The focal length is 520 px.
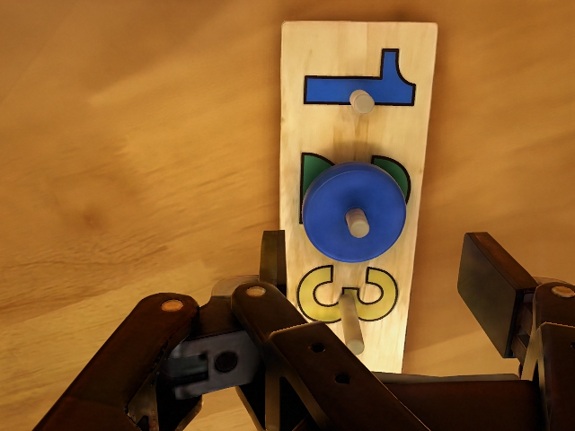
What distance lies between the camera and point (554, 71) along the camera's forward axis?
19.5cm

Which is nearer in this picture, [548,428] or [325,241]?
[548,428]

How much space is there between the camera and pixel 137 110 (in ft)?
0.643

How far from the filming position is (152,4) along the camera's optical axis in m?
0.183

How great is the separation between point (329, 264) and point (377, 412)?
0.426ft

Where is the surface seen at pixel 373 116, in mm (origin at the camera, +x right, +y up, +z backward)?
(31, 36, -187)

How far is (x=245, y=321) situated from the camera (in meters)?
0.110

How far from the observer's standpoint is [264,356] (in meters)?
0.102

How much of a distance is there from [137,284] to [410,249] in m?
0.114

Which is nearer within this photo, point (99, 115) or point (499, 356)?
point (99, 115)

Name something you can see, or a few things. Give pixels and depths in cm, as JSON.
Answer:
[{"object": "blue disk", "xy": [321, 206], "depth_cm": 18.8}]

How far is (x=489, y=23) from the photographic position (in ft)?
0.617

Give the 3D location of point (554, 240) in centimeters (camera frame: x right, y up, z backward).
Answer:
(11.2, -1.0, -21.9)

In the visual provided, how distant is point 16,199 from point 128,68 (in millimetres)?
71

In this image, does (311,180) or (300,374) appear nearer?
(300,374)

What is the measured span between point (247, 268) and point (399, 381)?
0.429ft

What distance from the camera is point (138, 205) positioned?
0.209 m

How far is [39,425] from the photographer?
0.080 metres
